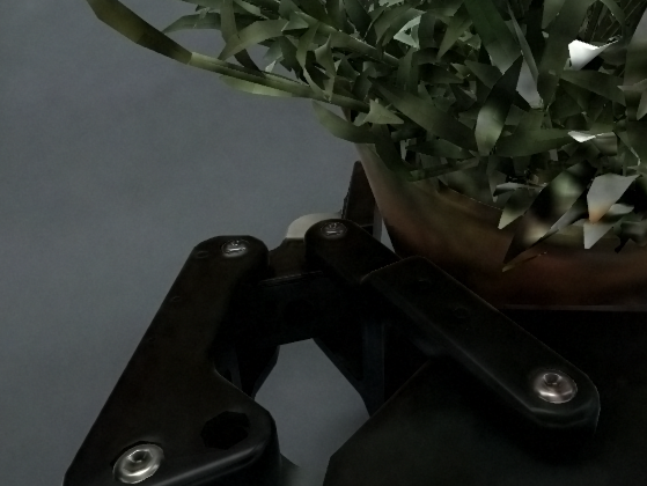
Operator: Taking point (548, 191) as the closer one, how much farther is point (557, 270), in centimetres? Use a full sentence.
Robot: Along the depth axis, point (557, 270) lies beyond point (548, 191) by 3 centimetres.
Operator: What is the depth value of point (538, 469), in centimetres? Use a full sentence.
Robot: From the viewpoint of this photo, point (538, 469) is 7 centimetres away.
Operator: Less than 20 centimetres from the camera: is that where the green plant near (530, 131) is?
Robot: yes
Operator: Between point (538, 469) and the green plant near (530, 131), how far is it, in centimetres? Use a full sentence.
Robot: The straight-line distance between the green plant near (530, 131) and point (538, 469) is 4 centimetres.
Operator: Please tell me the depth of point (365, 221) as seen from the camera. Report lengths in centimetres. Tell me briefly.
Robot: Point (365, 221) sits 13 centimetres from the camera.
